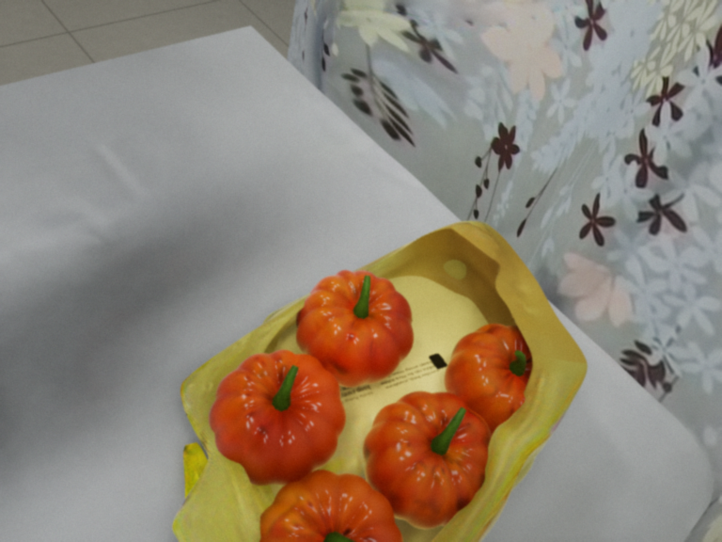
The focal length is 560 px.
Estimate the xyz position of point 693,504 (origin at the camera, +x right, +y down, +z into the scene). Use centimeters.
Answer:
(25.4, 17.9, 43.0)

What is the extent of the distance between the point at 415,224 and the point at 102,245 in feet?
0.904

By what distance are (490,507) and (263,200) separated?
0.321 metres

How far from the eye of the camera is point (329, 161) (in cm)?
56.4

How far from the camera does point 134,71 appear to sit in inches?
22.86

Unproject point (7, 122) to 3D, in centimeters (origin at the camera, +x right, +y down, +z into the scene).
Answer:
(-31.7, -13.3, 50.5)

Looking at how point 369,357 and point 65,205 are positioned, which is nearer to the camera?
point 369,357

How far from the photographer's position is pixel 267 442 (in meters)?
0.325

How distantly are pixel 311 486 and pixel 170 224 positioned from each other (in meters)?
0.263

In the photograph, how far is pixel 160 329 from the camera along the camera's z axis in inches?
16.54

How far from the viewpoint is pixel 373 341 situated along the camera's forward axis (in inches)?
15.04

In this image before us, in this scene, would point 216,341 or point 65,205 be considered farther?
point 65,205

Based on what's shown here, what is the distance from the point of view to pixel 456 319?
1.574 feet

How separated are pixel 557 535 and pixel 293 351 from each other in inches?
9.00

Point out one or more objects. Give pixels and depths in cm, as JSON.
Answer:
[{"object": "orange pumpkin", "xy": [361, 306], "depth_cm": 39.1}]

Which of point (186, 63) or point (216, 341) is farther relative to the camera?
point (186, 63)

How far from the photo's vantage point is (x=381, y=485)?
345 mm

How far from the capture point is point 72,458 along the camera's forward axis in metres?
0.356
